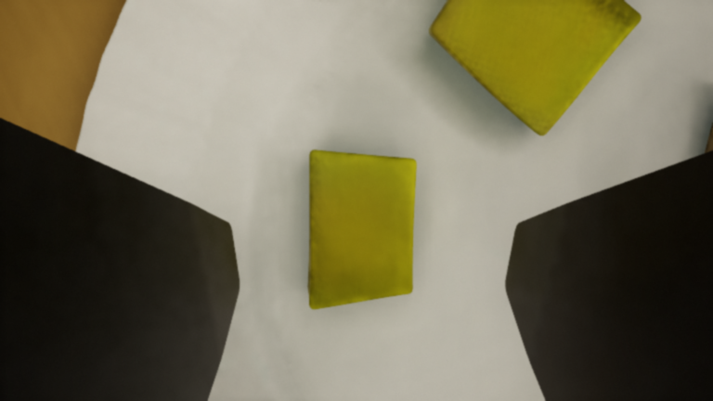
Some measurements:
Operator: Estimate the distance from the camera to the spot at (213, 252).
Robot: It's 2.6 inches away.
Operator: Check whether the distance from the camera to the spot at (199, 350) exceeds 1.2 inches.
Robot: Yes.
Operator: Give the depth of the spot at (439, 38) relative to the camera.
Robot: About 4.4 inches from the camera.
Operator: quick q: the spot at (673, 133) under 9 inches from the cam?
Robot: Yes.
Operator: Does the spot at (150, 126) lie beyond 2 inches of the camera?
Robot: Yes.
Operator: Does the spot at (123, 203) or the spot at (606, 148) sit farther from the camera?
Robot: That would be the spot at (606, 148).
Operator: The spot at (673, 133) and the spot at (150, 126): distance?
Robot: Close to 4.5 inches.
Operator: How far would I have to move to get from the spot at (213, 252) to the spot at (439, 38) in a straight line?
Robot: 2.7 inches
